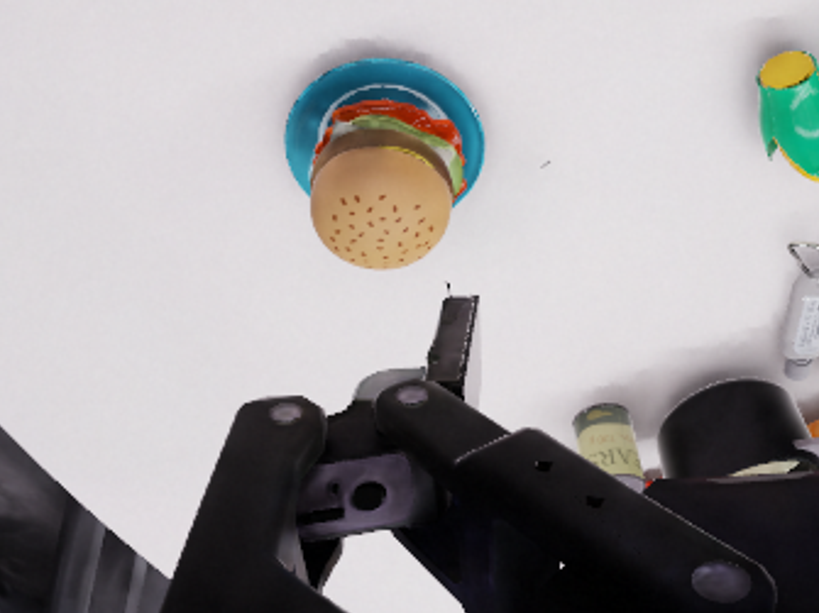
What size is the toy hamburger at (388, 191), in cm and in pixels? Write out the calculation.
Actual size ≈ 7.6 cm
Opposite edges: (388, 100), (388, 270)
Apparent size = 270 − 100 = 170 px
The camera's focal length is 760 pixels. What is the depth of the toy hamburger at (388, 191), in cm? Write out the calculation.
Distance from the camera = focal length × actual size ÷ apparent size = 760 × 7.6 ÷ 170 = 34.0 cm
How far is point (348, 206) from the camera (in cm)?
31.6
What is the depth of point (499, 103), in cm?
36.9
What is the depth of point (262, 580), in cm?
7.3
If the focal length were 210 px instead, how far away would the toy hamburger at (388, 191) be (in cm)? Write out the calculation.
Distance from the camera = focal length × actual size ÷ apparent size = 210 × 7.6 ÷ 170 = 9.4 cm
